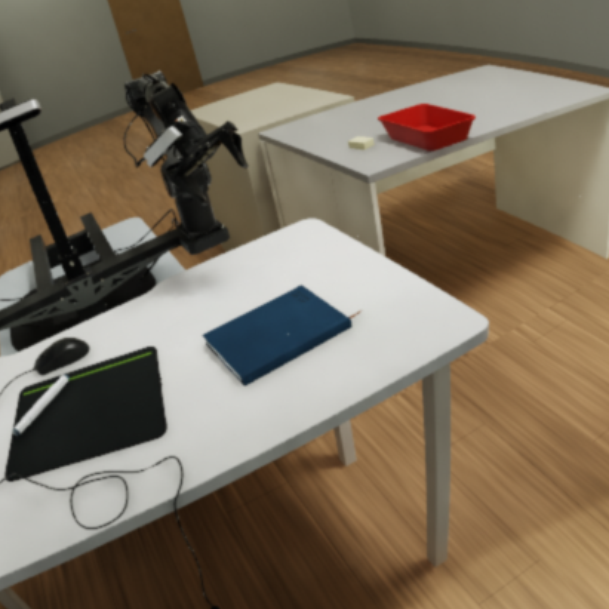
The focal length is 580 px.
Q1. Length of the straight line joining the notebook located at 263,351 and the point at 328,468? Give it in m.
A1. ~0.9 m

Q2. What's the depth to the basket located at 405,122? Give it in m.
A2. ~1.8 m

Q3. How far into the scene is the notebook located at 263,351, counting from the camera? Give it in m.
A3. ~0.9 m

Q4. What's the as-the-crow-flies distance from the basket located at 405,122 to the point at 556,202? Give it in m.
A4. ~1.1 m

